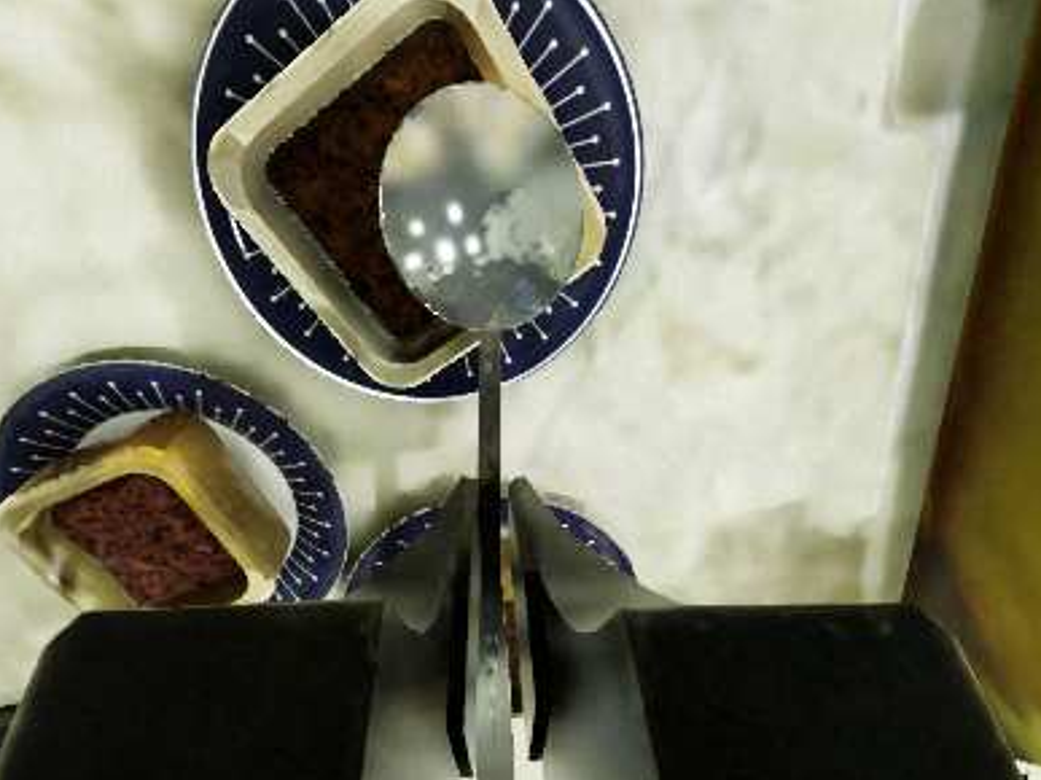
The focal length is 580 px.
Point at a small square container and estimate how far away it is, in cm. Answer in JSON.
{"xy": [176, 477], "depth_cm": 21.6}
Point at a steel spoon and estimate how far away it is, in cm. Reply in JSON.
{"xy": [469, 216], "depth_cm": 13.4}
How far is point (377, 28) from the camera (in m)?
0.151
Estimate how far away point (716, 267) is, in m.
0.232
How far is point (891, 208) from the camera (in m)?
0.224
